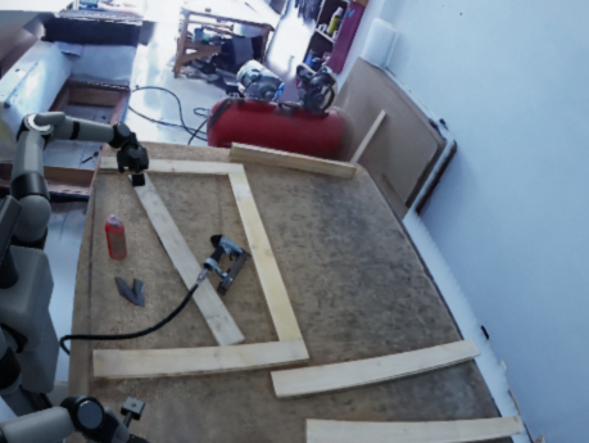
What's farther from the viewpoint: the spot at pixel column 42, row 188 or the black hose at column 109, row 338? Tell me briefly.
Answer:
The more distant is the black hose at column 109, row 338.
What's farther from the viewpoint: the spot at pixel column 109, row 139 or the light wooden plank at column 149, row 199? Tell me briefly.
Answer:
The more distant is the light wooden plank at column 149, row 199.
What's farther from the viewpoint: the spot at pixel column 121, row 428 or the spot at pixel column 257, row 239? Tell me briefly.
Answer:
The more distant is the spot at pixel column 257, row 239.
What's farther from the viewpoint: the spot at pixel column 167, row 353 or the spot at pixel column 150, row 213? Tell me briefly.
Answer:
The more distant is the spot at pixel column 150, row 213.
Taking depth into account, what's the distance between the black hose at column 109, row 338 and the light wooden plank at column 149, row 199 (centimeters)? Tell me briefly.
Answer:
Close to 63.7cm.
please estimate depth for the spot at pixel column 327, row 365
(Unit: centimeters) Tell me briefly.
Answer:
Estimated at 115.4cm.
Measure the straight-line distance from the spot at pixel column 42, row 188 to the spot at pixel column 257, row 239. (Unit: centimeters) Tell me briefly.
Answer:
Straight line: 86.3cm.
